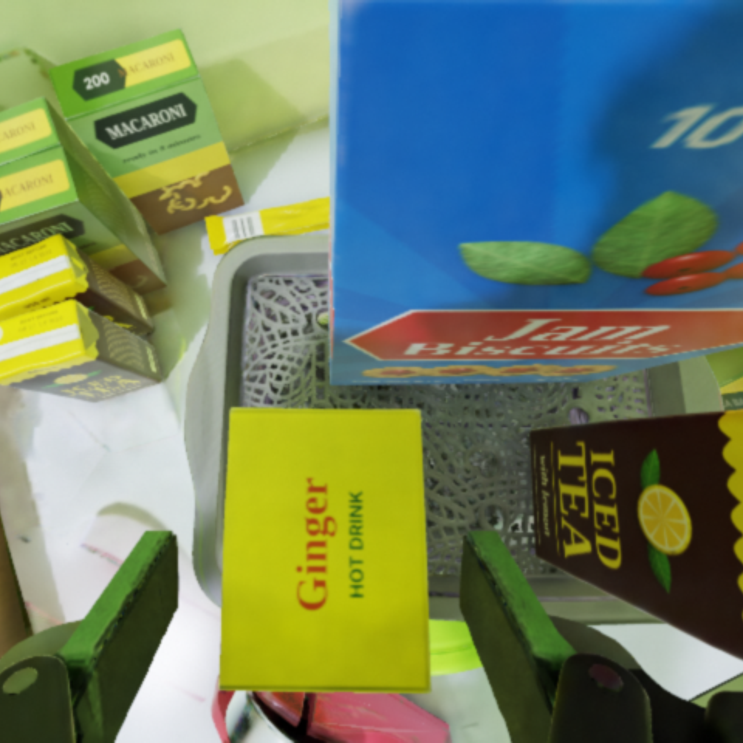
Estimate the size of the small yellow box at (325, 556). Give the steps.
Real size: about 6.5 cm
Edges: (324, 691), (328, 408)
Apparent size = sqrt((328 - 324)^2 + (691 - 408)^2) = 283 px
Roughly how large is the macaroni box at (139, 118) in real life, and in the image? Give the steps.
Real size: about 15.0 cm
Edges: (115, 48), (178, 228)
Apparent size = sqrt((178 - 115)^2 + (228 - 48)^2) = 191 px
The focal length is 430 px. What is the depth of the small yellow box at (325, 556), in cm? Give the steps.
Distance from the camera = focal length * real size / apparent size = 430 * 6.5 / 283 = 9.9 cm
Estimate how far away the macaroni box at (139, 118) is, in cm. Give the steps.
Distance from the camera = focal length * real size / apparent size = 430 * 15.0 / 191 = 33.8 cm
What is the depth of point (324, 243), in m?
0.226
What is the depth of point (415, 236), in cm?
6.2
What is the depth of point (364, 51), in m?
0.033
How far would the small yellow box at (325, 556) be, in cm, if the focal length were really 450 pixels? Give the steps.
Distance from the camera = focal length * real size / apparent size = 450 * 6.5 / 283 = 10.3 cm
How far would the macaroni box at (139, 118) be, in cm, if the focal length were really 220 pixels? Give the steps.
Distance from the camera = focal length * real size / apparent size = 220 * 15.0 / 191 = 17.3 cm
